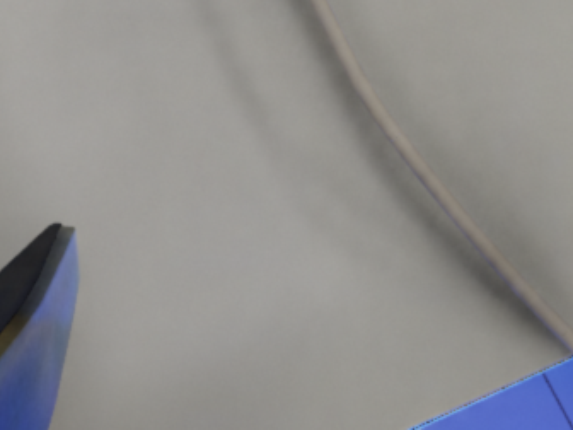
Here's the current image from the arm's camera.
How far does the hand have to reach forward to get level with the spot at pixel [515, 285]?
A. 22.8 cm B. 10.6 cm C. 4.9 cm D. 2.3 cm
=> C
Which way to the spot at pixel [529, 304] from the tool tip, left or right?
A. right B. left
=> A
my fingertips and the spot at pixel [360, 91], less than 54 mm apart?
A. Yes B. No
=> B
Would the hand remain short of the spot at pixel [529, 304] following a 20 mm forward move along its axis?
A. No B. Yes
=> B
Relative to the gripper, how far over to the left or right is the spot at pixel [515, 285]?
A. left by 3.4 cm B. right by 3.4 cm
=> B
